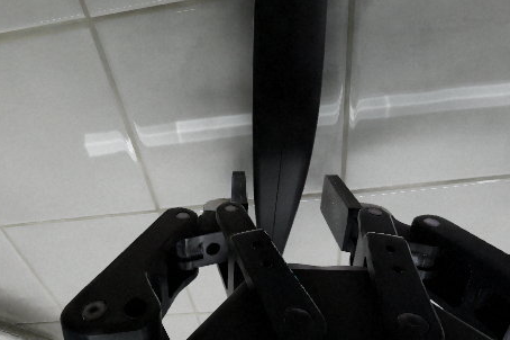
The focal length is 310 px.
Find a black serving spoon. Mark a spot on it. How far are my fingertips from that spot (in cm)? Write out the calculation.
Where the fingertips would meet: at (283, 189), depth ~ 17.1 cm
Black serving spoon: at (294, 9), depth ~ 11.1 cm
Ahead = object depth - fingertip depth = 11.1 - 17.1 = -6.0 cm
Right of the fingertips ~ -0.7 cm
Down from the fingertips ~ -6.9 cm
Straight-line distance = sqrt(ahead**2 + right**2 + down**2) = sqrt((-6.0)**2 + (-0.7)**2 + (-6.9)**2) = 9.2 cm
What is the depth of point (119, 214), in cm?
20.0
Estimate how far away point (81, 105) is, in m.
0.159
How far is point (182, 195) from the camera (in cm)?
18.8
